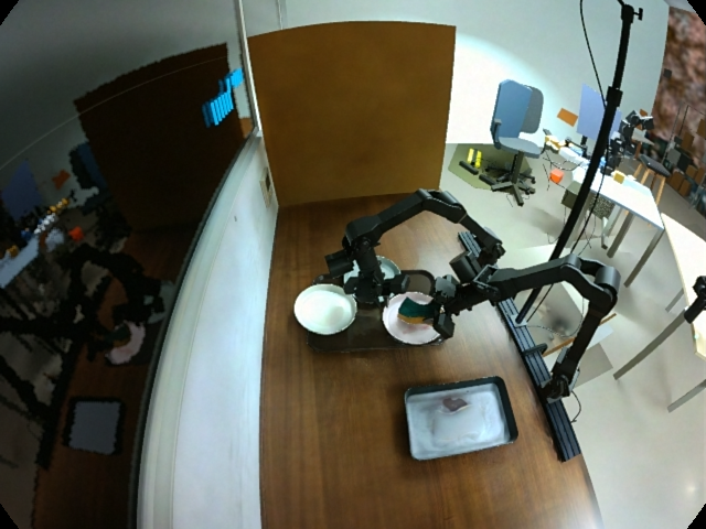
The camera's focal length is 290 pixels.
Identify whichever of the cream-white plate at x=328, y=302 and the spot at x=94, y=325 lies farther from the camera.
cream-white plate at x=328, y=302
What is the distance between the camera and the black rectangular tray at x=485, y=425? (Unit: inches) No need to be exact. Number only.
23
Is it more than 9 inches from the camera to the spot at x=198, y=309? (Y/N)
Y
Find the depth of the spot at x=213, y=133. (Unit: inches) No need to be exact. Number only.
26
